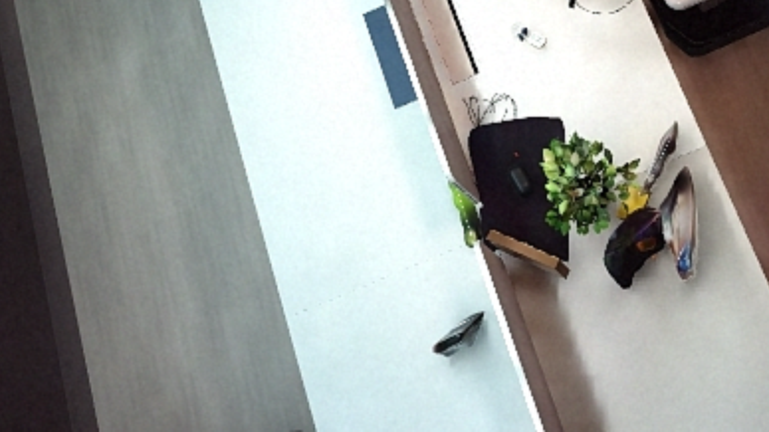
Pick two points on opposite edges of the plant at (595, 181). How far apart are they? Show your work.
Real size: about 25.3 cm
Opposite edges: (545, 185), (633, 179)
Size in the image = sqrt((633 - 545)^2 + (185 - 179)^2) = 88 px
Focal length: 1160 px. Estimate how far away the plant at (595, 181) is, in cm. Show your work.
Depth = focal length * real size / size in the image = 1160 * 25.3 / 88 = 333.5 cm
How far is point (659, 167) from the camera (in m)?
3.419
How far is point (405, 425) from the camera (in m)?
3.447
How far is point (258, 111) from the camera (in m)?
3.906
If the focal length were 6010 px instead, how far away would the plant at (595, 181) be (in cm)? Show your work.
Depth = focal length * real size / size in the image = 6010 * 25.3 / 88 = 1727.9 cm
